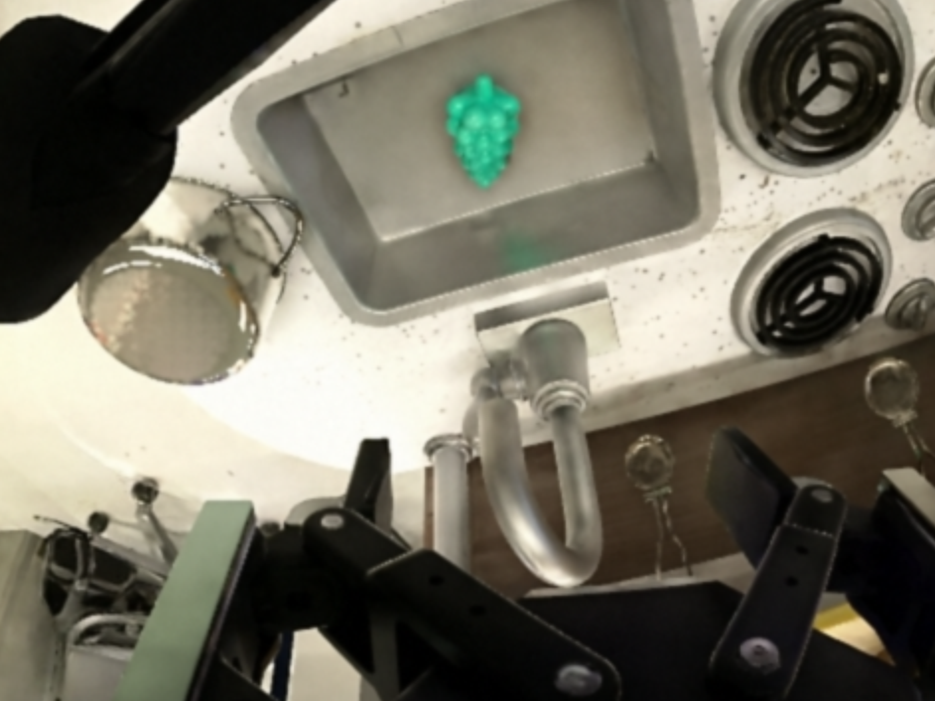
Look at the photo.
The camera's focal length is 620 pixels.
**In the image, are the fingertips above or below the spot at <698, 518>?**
above

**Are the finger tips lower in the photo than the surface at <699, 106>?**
yes

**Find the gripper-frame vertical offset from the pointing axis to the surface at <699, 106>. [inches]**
up: 4.4 inches

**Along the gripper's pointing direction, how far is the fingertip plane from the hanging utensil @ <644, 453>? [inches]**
8.7 inches

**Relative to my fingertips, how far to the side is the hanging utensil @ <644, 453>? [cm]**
right: 11.3 centimeters

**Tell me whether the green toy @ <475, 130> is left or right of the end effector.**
left

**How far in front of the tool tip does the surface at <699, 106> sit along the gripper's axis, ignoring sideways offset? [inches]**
6.8 inches

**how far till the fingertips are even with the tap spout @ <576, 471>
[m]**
0.142 meters

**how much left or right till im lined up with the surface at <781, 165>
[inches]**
right: 6.6 inches

